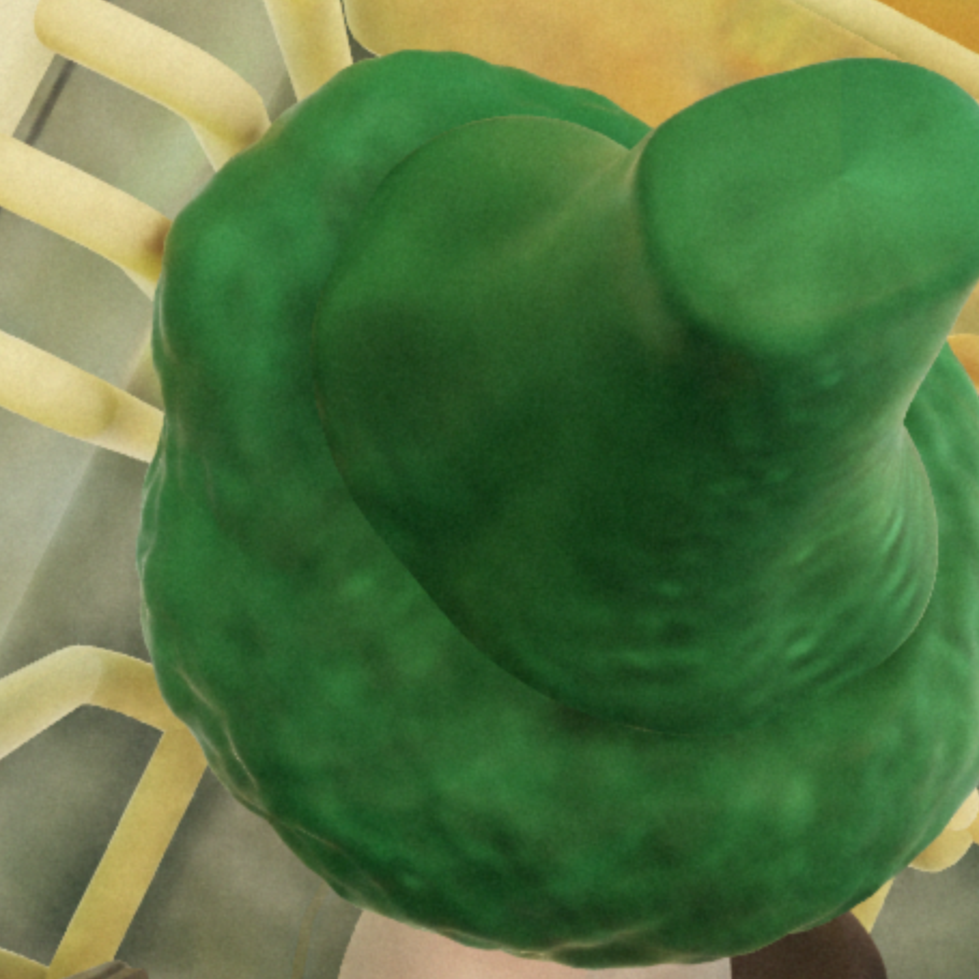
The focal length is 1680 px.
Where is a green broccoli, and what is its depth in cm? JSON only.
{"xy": [551, 562], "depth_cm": 7.2}
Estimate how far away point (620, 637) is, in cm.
7.2
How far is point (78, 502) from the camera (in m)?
0.14
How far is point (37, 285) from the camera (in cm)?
10.5
